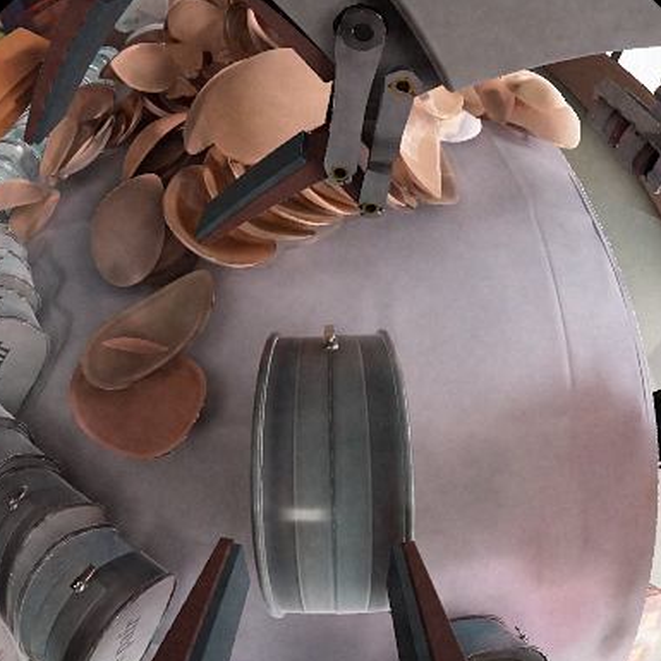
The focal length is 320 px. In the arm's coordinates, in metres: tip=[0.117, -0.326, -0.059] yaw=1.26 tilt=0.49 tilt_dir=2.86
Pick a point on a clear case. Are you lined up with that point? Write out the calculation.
Clear case: at (369, 478)
Where the gripper would land: (320, 546)
Offset right in the image: about 0.019 m
Offset up in the image: about 0.027 m
Image right, in the arm's axes = (cos(yaw), sin(yaw)) = (cos(1.26), sin(1.26)) = (0.306, 0.952)
Image up, in the arm's axes = (-sin(yaw), cos(yaw)) = (-0.952, 0.306)
Move = offset right * image right + offset up * image up = 0.019 * (0.306, 0.952) + 0.027 * (-0.952, 0.306) = (-0.020, 0.026) m
Goal = tip + move = (0.117, -0.326) + (-0.020, 0.026) = (0.097, -0.300) m
Distance to move = sqrt((-0.020)^2 + 0.026^2) = 0.033 m
Lined up (within 0.02 m)? 0.033 >= 0.02, so no
